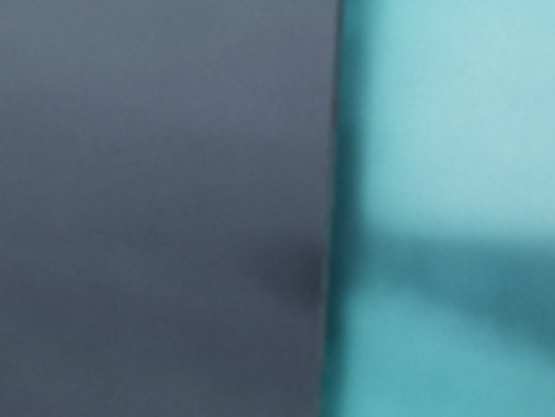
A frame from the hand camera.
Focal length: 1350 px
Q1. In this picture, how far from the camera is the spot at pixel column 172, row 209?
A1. Around 162mm

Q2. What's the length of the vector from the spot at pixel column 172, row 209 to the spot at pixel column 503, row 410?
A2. Around 51mm

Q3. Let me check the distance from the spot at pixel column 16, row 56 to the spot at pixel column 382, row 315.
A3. Around 56mm

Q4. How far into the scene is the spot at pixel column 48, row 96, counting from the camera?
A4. Around 156mm

